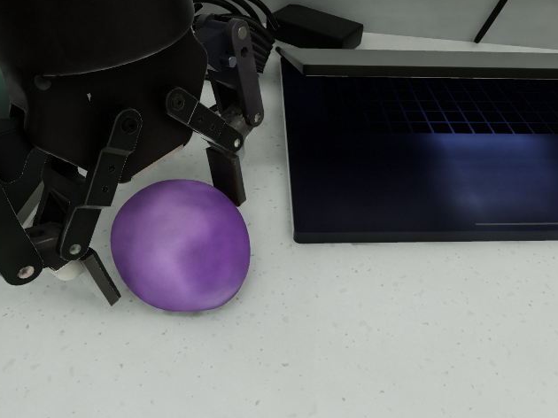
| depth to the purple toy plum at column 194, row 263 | 205 mm |
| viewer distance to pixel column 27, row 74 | 131 mm |
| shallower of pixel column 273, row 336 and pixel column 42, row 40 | Pixel column 42, row 40 |
